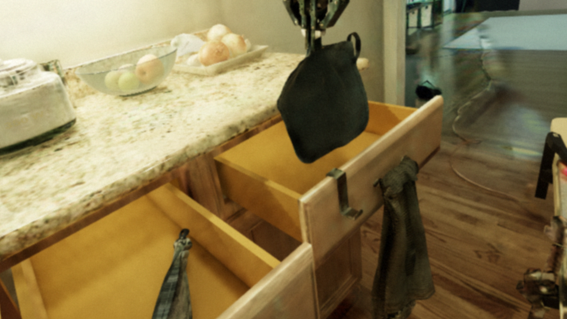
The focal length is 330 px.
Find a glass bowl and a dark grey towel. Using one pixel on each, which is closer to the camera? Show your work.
Glass bowl: pixel (128, 85), depth ≈ 87.7 cm
Dark grey towel: pixel (394, 266), depth ≈ 62.1 cm
Compare the depths: 62.1 < 87.7
Answer: dark grey towel
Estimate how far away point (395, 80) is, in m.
2.23
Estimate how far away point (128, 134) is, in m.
0.69
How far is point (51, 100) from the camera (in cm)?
71.1
